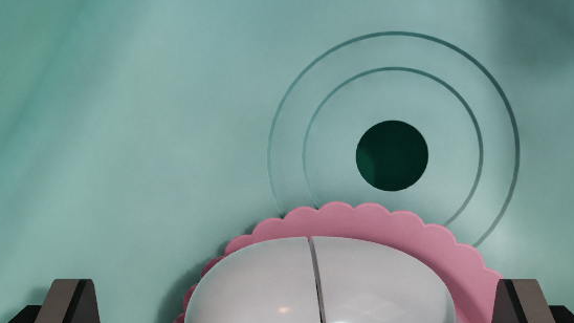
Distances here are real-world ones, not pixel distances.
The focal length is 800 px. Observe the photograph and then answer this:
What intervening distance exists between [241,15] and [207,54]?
13mm

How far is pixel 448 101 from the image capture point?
0.196 meters

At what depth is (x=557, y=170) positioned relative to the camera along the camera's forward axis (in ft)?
0.631

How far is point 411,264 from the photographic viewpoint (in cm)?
17.2

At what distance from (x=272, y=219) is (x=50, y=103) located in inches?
2.41

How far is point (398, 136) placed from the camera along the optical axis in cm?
22.7

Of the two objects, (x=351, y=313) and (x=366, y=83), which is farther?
(x=366, y=83)

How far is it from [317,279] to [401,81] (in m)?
0.058

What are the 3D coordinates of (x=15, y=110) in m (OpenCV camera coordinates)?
(-0.063, -0.012, 0.185)

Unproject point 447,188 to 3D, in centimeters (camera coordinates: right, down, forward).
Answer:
(4.0, 0.7, 19.8)

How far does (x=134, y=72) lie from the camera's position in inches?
7.82

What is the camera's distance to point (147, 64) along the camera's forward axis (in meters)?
0.198

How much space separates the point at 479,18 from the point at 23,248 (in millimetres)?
128

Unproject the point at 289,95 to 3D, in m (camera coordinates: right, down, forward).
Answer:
(0.001, -0.016, 0.198)

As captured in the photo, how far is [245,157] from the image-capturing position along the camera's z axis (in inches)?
7.83

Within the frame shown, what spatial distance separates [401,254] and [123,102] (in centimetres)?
7.9

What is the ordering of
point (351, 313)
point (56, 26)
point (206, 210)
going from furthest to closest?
point (206, 210) → point (56, 26) → point (351, 313)

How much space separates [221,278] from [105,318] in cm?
5.2

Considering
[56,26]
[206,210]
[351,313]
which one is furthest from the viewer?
[206,210]

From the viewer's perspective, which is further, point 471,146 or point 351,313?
point 471,146

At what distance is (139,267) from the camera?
7.99 inches

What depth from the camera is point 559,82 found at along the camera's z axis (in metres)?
0.191
